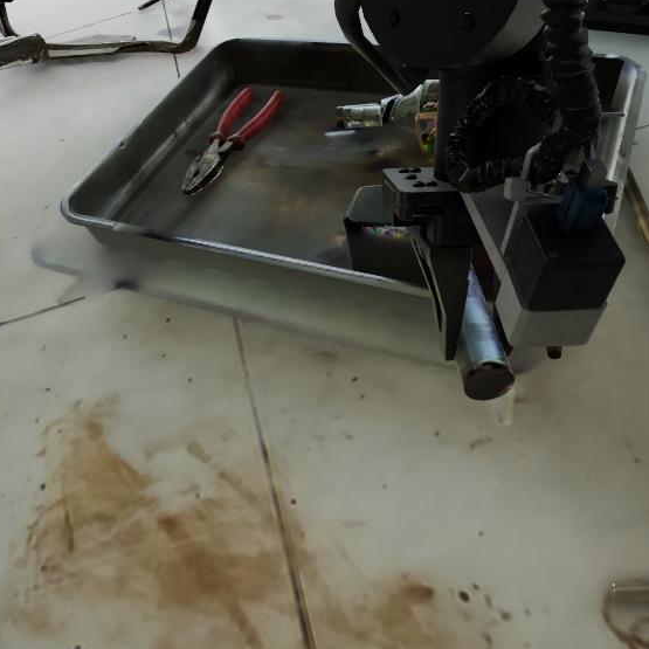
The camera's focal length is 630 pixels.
I'm trying to tell which is farther from the camera, pixel (527, 207) or the red handled pliers at pixel (198, 172). -> The farther one is the red handled pliers at pixel (198, 172).
What's the distance from my viewpoint to pixel (518, 331)? Report lengths in centimeters. -> Depth: 24.5 cm.
How much farther from the camera is pixel (50, 42) than pixel (225, 234)? Report lengths in centimeters. -> Around 31.8 cm deeper.
Can you tell if pixel (489, 150) is closer to the camera than pixel (585, 312)? -> No
